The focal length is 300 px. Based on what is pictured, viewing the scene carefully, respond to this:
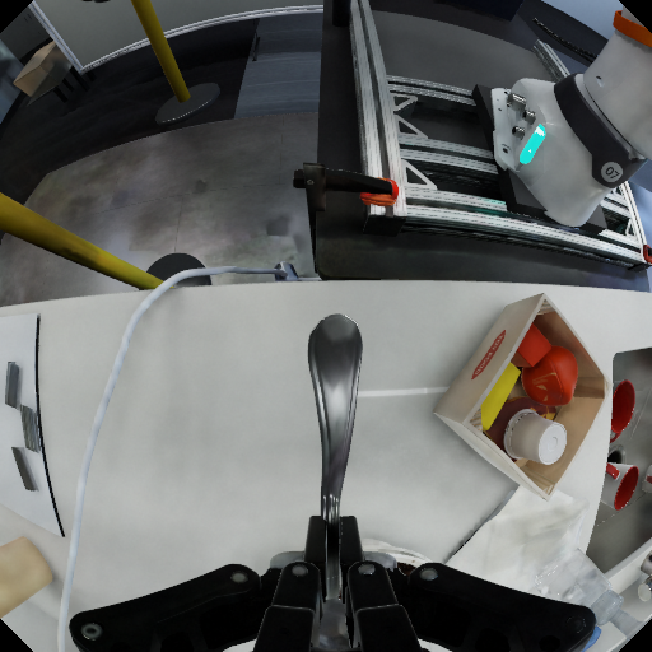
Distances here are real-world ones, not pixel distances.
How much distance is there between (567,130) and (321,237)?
285mm

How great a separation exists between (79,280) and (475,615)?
5.608ft

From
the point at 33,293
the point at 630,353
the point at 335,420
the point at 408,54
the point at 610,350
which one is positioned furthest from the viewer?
the point at 33,293

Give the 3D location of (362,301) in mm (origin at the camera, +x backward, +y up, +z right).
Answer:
(-265, 22, 32)

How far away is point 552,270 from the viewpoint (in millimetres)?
314

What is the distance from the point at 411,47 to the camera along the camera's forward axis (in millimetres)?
364

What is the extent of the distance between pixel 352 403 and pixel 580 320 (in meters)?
0.325

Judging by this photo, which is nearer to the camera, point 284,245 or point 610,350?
point 610,350

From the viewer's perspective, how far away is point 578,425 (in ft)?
0.678

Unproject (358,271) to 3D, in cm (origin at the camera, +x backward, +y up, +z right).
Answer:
(-31.0, 5.6, 3.4)

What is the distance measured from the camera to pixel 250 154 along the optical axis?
1.224 m

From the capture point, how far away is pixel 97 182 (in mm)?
1216

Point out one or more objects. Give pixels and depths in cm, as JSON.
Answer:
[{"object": "clear small bottle", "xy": [557, 577], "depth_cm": 19.0}, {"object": "white cup", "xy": [530, 433], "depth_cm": 20.4}, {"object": "red toy", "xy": [550, 380], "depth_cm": 20.9}, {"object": "wooden box", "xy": [467, 404], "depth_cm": 20.4}, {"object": "white cable", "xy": [282, 271], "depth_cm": 45.7}]

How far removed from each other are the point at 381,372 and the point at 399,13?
740mm

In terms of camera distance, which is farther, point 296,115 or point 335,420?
point 296,115

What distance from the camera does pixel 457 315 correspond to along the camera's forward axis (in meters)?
0.265

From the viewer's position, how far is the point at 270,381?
10.08 inches

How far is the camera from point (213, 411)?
25.2cm
